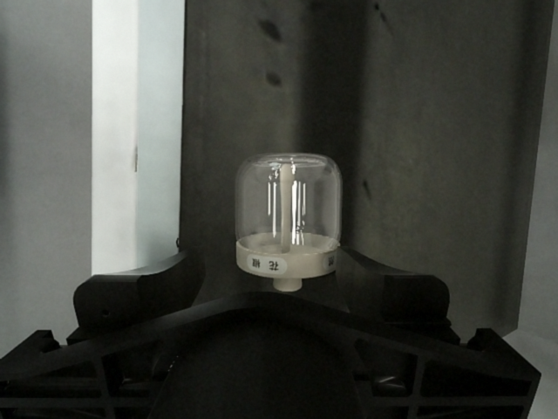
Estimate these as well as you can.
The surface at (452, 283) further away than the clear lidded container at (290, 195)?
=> yes
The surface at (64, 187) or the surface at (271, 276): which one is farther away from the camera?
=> the surface at (64, 187)
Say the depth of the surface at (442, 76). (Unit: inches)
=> approx. 13.9 inches
